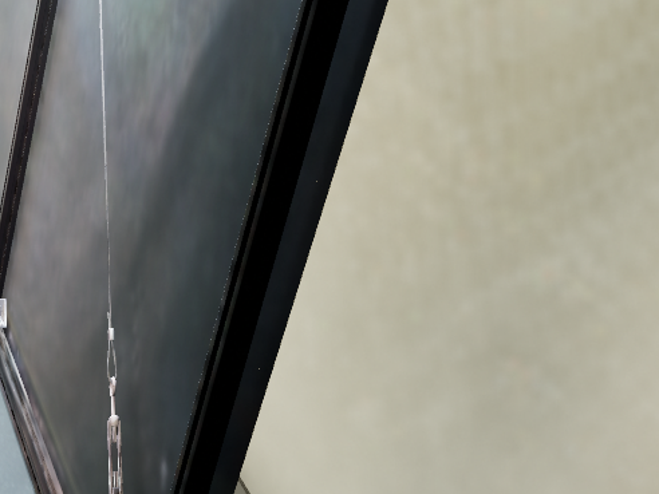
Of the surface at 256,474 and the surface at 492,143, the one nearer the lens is the surface at 492,143.
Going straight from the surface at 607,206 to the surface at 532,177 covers fifteen centimetres.
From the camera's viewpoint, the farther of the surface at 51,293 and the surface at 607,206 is the surface at 607,206.
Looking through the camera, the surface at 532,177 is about one hundred forty-eight centimetres away.
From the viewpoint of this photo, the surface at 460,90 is one hundred sixty-three centimetres away.
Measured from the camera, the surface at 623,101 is one hundred thirty-five centimetres away.
